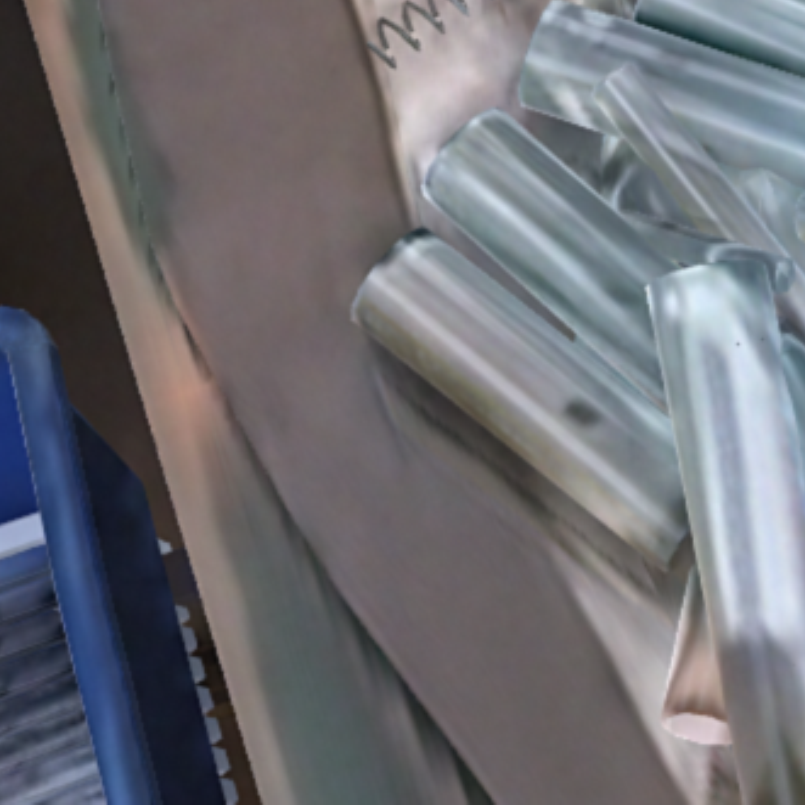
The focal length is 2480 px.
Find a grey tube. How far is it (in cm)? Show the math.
Position in the image: (628, 441)
Opposite edges: (503, 440), (578, 347)
Span in pixels = sqrt((578 - 503)^2 + (440 - 347)^2) = 119 px
True span: about 2.0 cm
Depth = focal length * true span / span in pixels = 2480 * 2.0 / 119 = 41.7 cm
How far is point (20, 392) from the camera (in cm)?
62.2
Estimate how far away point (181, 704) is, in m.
0.709
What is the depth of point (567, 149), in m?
0.453
